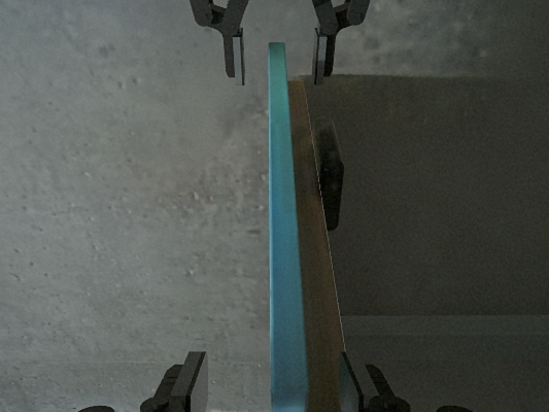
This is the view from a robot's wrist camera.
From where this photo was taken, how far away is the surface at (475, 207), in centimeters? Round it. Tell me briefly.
The depth at the surface at (475, 207) is 65 cm.
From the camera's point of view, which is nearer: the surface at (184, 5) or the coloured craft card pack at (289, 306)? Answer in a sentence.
Out of the surface at (184, 5) and the coloured craft card pack at (289, 306), closest to the camera is the coloured craft card pack at (289, 306).
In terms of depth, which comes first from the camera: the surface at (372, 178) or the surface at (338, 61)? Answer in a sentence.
The surface at (372, 178) and the surface at (338, 61) differ in depth, and the closer of them is the surface at (338, 61).
